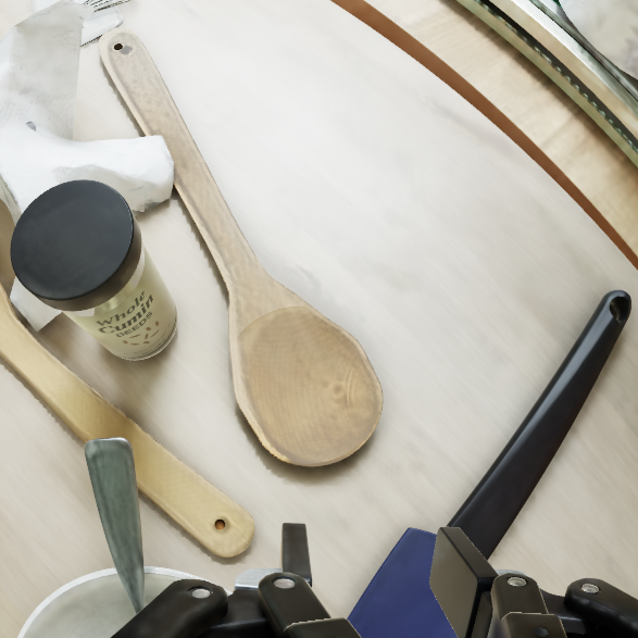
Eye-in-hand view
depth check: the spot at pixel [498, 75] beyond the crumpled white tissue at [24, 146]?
Yep.
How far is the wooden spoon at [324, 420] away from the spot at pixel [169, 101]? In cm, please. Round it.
About 22 centimeters.
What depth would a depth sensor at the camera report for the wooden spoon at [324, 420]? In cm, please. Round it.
About 28 centimeters.
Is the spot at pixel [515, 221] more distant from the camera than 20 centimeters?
Yep.
